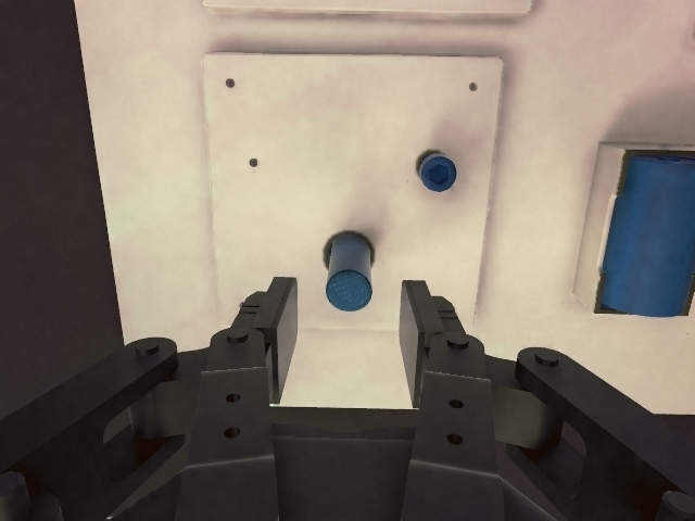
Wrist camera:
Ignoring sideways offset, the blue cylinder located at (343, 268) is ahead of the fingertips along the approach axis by 18 mm.
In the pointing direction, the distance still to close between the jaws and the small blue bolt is 42 mm.
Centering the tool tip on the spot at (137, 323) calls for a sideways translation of 98 mm to the left.
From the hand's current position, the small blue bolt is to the right.
